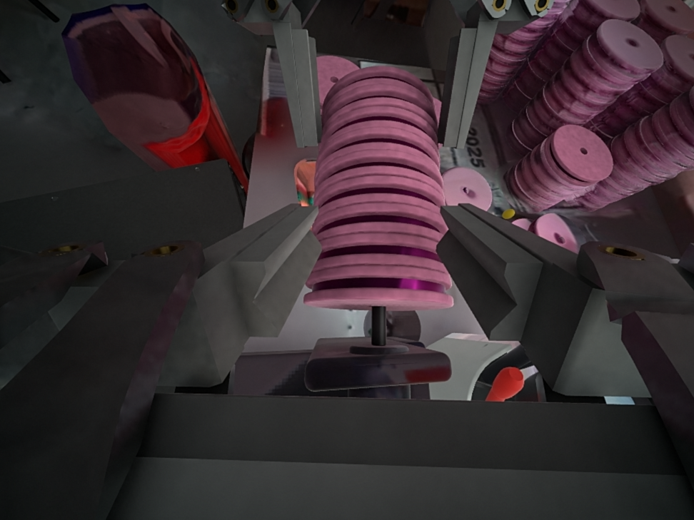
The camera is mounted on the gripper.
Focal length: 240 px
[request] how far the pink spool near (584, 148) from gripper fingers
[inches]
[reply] Looks like 14.7in.
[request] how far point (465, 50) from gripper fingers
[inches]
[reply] Looks like 4.1in.
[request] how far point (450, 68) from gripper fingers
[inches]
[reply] Looks like 4.3in.
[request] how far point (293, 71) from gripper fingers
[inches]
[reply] Looks like 3.9in.
